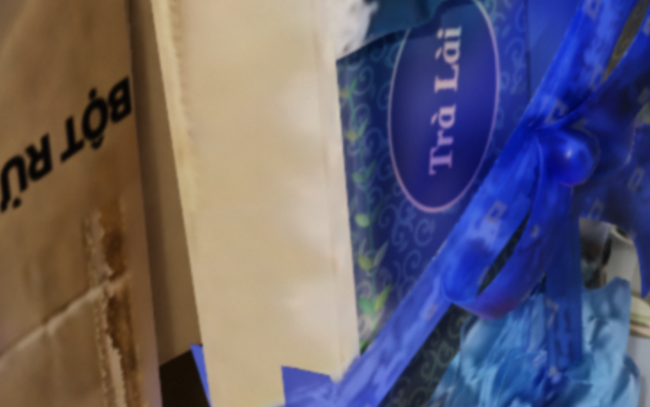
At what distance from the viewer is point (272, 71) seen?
64.2 centimetres

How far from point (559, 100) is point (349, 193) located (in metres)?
0.056

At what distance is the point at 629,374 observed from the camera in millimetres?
780

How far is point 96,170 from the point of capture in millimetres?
753

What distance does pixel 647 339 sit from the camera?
837 mm

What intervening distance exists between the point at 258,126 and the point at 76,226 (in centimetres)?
11.2

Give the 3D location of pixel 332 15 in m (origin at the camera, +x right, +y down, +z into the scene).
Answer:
(0.002, -0.043, 0.635)

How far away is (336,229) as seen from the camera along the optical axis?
0.657 meters

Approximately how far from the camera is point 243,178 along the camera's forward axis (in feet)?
2.188

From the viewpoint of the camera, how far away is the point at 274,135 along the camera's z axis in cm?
65.2

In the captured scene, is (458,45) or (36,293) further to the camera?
(36,293)

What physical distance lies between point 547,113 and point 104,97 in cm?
13.0

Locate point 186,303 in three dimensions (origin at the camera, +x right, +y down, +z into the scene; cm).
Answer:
(-4.3, 3.1, 86.4)

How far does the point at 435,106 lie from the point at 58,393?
0.142 meters

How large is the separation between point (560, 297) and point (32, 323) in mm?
141

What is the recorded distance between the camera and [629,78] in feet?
2.241

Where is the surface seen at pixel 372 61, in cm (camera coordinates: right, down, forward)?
(1.1, -3.4, 67.4)

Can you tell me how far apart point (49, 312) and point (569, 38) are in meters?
0.164

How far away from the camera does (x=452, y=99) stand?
703mm
